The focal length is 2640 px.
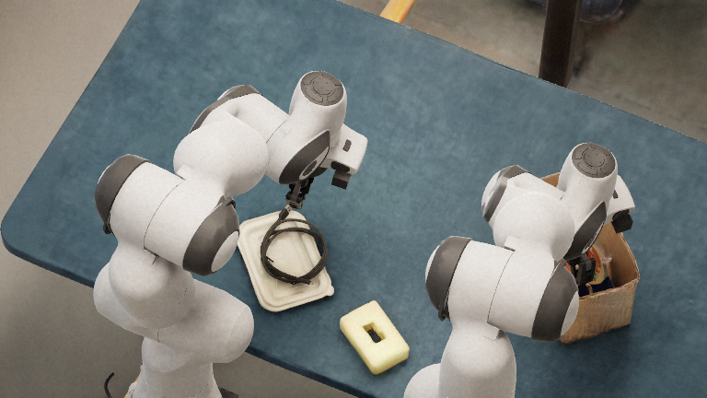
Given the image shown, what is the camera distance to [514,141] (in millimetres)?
4627

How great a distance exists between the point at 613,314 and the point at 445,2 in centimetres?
148.8

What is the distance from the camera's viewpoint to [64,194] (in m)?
4.549

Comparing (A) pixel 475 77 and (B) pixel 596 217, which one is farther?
(A) pixel 475 77

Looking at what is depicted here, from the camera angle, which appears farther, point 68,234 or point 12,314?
point 12,314

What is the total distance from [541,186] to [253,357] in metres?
1.327

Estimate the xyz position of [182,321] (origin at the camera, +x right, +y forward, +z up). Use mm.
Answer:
(-258, 3982, -186)

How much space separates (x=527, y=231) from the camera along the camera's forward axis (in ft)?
12.167

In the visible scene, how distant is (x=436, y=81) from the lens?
4.692 m

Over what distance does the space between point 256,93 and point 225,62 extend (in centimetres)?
61.5

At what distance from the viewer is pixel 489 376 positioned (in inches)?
144.73

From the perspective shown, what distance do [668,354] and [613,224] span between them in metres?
0.314

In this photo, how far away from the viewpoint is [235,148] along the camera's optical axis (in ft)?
12.364

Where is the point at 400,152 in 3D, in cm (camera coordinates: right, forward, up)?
(8.3, 461.0, 8.1)

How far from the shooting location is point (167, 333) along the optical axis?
399.8 cm

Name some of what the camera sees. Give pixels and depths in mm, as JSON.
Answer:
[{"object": "yellow foam block", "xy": [373, 320], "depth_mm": 4394}, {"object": "black cable", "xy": [268, 269], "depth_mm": 4461}]

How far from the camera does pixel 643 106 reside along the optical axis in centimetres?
558.1

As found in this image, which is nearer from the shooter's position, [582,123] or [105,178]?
[105,178]
